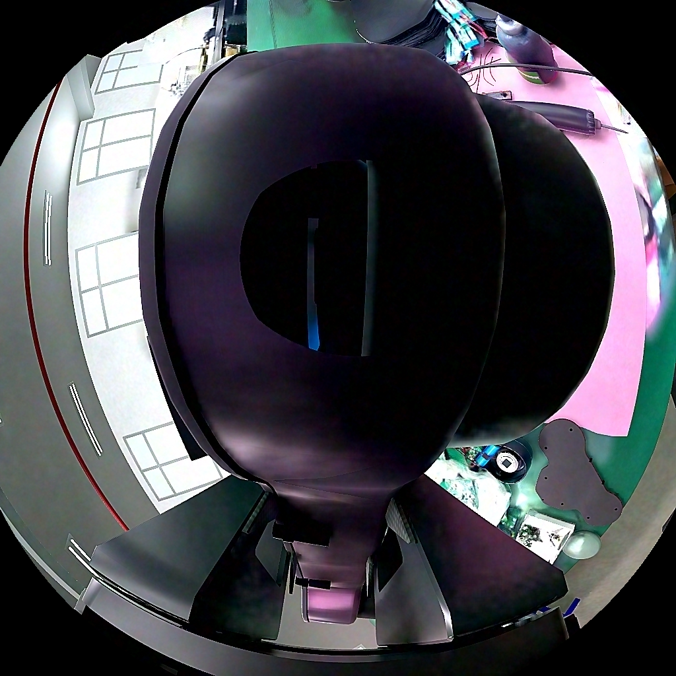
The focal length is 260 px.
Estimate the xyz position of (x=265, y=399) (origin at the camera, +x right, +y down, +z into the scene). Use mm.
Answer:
(-6, 5, 20)

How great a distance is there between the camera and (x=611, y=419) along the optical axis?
0.704 ft

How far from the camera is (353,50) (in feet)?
0.05

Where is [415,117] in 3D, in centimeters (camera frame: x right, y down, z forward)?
(0.5, -1.5, 1.3)

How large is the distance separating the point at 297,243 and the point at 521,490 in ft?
1.94

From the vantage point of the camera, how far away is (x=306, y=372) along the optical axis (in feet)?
0.06

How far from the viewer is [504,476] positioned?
1.224 ft

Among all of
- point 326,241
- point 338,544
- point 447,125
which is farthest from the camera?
point 338,544

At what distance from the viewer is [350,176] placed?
3.5 centimetres

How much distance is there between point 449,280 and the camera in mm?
21

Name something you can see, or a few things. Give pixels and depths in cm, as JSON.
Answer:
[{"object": "dark cord", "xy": [465, 72], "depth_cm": 19.9}]

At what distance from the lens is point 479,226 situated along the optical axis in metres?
0.01

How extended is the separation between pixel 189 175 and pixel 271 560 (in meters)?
0.09

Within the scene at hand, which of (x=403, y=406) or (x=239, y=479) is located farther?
(x=239, y=479)

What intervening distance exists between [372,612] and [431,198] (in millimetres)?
175

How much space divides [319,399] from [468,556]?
37mm

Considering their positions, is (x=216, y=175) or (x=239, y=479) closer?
(x=216, y=175)

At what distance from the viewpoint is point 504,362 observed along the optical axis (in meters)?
0.02
